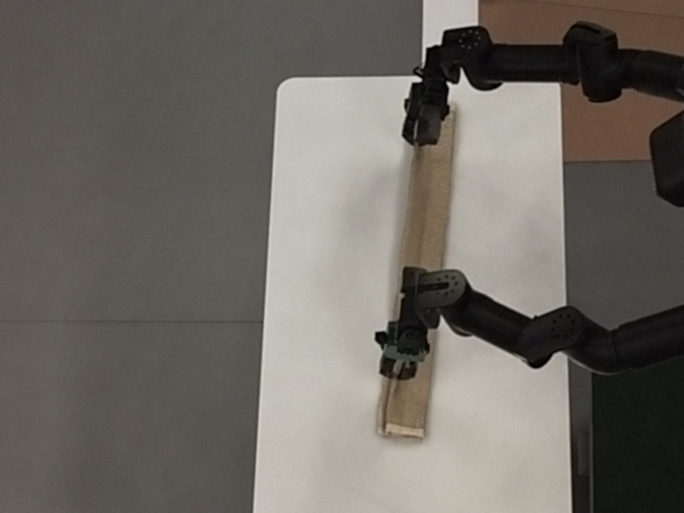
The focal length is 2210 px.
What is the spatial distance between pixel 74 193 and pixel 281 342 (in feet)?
4.43

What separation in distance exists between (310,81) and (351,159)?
224mm

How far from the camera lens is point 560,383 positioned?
4.27 m

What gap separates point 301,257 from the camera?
14.641ft

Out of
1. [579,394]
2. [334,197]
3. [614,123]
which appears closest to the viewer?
[334,197]

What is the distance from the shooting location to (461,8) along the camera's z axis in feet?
18.88

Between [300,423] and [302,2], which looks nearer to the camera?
[300,423]

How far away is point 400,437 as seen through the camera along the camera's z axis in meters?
4.23

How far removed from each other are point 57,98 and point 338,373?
1.70m

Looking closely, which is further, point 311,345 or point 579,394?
point 579,394

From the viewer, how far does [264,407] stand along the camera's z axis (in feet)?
14.06

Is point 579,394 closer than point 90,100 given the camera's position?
Yes

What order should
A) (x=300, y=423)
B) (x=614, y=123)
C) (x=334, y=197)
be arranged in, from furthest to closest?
(x=614, y=123)
(x=334, y=197)
(x=300, y=423)

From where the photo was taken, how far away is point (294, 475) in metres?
4.20

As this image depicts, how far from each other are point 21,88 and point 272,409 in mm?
1772

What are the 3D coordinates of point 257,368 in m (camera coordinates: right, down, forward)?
(-0.201, 0.266, 5.243)

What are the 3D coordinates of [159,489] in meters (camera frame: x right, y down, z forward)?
(-0.421, 0.537, 5.097)

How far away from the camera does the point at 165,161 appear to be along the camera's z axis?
557.8cm

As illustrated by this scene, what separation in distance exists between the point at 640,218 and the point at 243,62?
1.12m

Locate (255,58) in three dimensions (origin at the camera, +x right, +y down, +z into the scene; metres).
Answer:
(-0.225, -0.513, 5.727)

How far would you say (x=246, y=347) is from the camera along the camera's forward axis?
17.311 feet

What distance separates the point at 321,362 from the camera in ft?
14.21

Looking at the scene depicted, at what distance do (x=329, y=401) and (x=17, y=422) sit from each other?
47.27 inches
